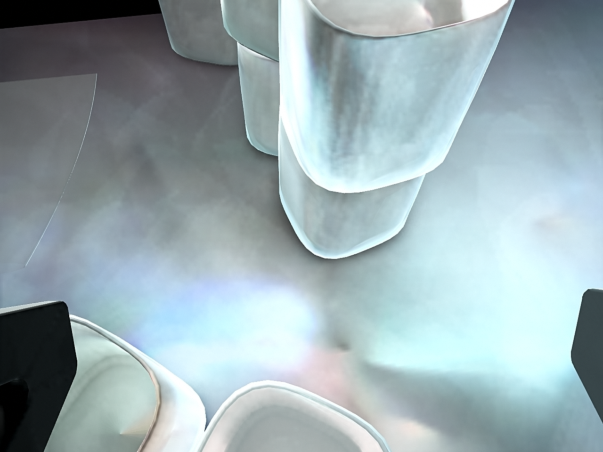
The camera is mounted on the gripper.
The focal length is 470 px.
Using depth, how far is point (33, 399) from point (600, 352)? Round it. Tell me briefly.
Around 9 cm.
Which object lies further away from the lens, point (193, 60) or point (585, 379)? Tell me briefly.
Point (193, 60), I'd say.
distance camera point (105, 1)
Round it. Tell me briefly.
Somewhere near 138 cm.
Is point (33, 399) nearer the camera than point (75, 13) is? (yes/no)
Yes.
Tell me the distance from the viewpoint to point (84, 18). Round it. Answer in a sentence.
I'd say 141 cm.
